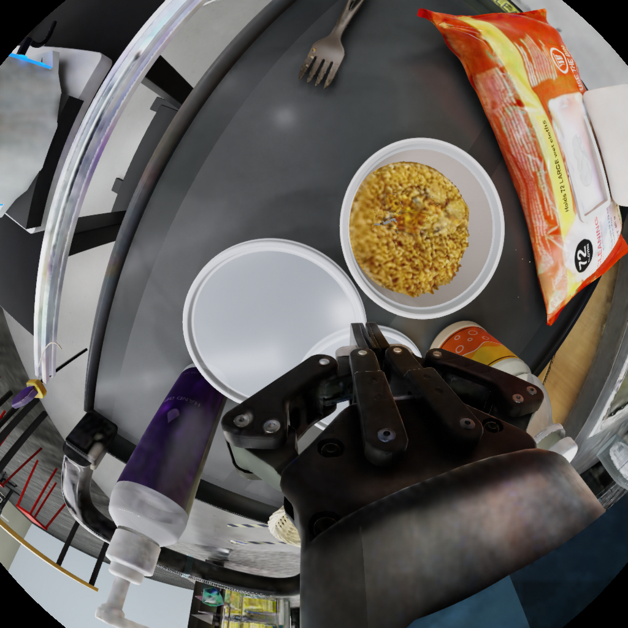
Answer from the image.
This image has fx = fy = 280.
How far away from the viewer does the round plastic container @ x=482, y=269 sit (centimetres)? 17.1 centimetres.
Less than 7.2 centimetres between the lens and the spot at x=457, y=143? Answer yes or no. No.
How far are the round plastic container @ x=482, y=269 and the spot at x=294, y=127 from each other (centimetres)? 16.8 centimetres.
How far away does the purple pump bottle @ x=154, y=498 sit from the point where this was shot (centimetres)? 10.2 centimetres.
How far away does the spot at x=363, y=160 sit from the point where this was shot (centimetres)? 17.4 centimetres.
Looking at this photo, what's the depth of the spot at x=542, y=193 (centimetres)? 15.1 centimetres.
